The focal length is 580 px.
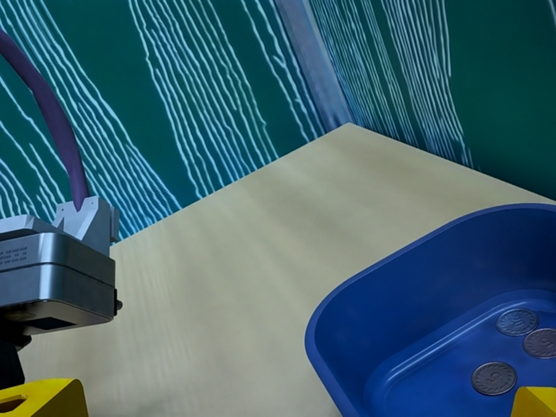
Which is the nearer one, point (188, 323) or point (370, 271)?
point (370, 271)

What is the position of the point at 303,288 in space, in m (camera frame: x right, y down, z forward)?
(0.021, 0.067, 0.484)

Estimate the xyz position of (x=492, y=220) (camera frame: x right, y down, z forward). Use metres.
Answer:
(0.128, 0.007, 0.344)

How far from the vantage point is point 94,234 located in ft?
0.759

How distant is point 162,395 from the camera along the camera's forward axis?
0.434 metres

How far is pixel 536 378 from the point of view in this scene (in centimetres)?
30.2

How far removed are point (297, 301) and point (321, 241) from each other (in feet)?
0.289

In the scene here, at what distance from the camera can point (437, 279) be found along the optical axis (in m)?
0.350

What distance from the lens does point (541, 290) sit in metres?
0.347

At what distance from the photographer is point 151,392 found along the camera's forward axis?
17.44 inches

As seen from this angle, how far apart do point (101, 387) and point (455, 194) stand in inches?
13.63

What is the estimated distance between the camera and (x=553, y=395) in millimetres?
84

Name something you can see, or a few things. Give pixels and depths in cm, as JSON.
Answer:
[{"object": "silver coin", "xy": [512, 328], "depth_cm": 33.9}]

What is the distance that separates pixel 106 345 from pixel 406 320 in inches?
12.11

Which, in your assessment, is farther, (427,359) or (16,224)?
(427,359)

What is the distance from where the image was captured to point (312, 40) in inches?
31.85

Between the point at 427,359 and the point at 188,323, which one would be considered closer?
the point at 427,359

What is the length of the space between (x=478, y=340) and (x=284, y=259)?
230mm
